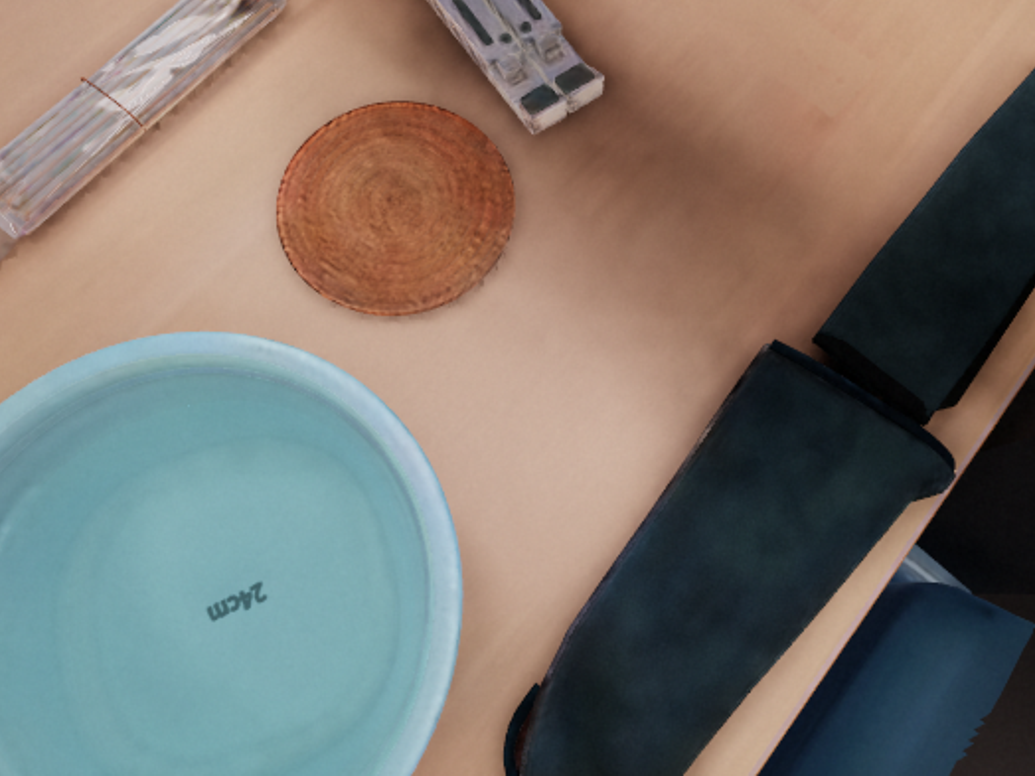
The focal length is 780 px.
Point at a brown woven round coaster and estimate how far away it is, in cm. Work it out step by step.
Position in the image: (392, 180)
Opposite edges: (277, 208), (515, 208)
Span in pixels = 515 - 277 = 238 px
Real span ~ 15.1 cm
Distance = focal length * real span / span in pixels = 780 * 15.1 / 238 = 49.5 cm
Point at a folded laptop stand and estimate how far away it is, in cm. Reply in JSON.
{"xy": [536, 77], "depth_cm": 52.8}
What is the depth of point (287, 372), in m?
0.380
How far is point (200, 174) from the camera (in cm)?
50.6
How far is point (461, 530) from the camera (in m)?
0.447
